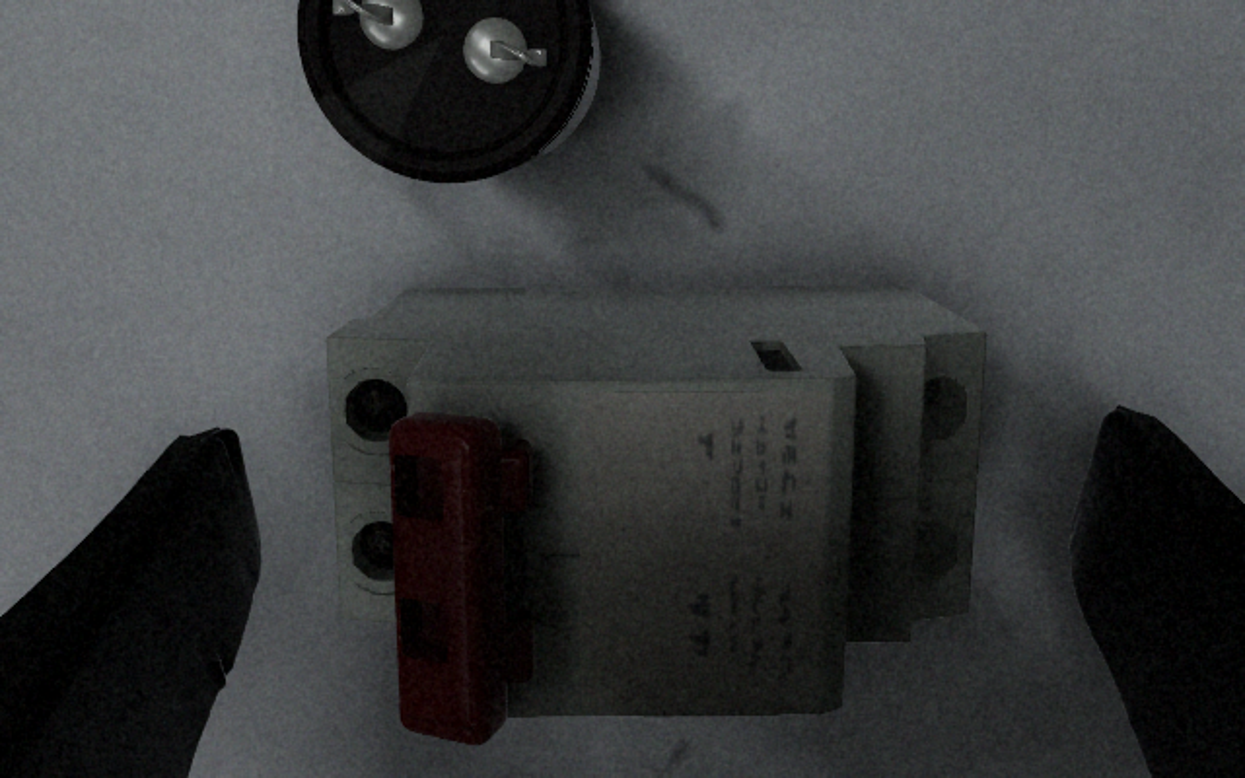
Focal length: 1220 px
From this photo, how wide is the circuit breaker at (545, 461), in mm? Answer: My estimate is 71mm.
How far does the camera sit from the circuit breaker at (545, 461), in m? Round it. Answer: That's 0.11m.
